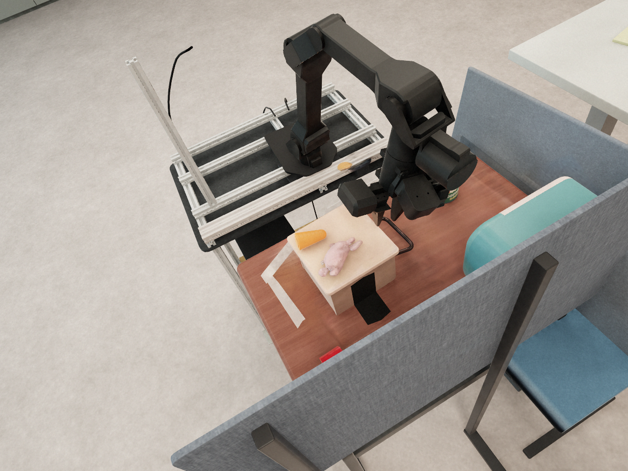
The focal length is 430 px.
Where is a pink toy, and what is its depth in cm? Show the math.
Position in the image: (335, 259)
Endpoints: (320, 276), (351, 236)
Size in the image = sqrt((351 - 320)^2 + (276 - 236)^2) = 51 px
Real size ≈ 8.8 cm
Depth = focal length * real size / size in the image = 430 * 8.8 / 51 = 74.2 cm
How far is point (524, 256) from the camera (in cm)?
51.0
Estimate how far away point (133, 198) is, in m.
2.15
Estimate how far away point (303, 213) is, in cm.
187.6
